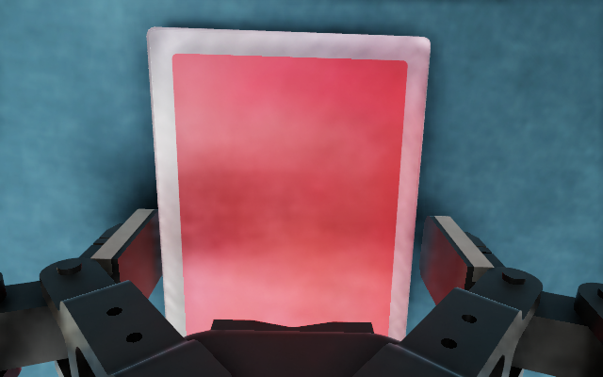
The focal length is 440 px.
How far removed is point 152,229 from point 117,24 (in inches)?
2.36

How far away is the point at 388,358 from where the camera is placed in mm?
63

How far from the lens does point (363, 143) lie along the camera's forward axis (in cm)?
13.3

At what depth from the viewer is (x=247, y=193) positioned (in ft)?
0.44

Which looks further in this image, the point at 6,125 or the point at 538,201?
the point at 538,201

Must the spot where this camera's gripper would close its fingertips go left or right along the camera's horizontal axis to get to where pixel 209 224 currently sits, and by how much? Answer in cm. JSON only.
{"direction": "left", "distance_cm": 2.6}

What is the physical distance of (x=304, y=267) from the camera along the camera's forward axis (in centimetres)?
14.4

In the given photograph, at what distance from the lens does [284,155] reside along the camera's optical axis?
13.2cm

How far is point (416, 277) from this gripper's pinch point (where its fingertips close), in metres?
0.05

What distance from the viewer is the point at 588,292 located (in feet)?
0.32

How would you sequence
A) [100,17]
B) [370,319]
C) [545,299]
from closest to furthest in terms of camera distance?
1. [545,299]
2. [100,17]
3. [370,319]

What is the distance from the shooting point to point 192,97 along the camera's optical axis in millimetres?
125

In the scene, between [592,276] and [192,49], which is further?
[592,276]

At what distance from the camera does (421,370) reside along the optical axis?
0.199ft

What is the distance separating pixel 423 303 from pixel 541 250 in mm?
47

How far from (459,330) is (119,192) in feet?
0.36

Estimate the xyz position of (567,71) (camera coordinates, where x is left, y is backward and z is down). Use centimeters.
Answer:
(-8.5, -14.2, -3.8)

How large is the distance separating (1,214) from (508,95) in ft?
0.55

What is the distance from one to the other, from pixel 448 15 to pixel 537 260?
0.09 m

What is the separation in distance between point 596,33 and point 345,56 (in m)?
0.08

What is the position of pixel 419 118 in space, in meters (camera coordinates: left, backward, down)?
(-0.035, -0.132, -0.021)

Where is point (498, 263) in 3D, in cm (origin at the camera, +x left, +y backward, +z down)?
(-5.3, -11.9, 2.0)

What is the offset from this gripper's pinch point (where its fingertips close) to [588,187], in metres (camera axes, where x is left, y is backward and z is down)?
(-0.103, -0.003, -0.016)

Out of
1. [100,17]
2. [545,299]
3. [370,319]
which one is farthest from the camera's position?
[370,319]

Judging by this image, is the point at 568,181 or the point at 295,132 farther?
the point at 568,181

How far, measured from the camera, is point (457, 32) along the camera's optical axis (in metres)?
0.14

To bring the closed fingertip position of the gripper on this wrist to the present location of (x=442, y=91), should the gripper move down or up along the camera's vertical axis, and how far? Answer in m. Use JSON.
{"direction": "up", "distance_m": 0.046}
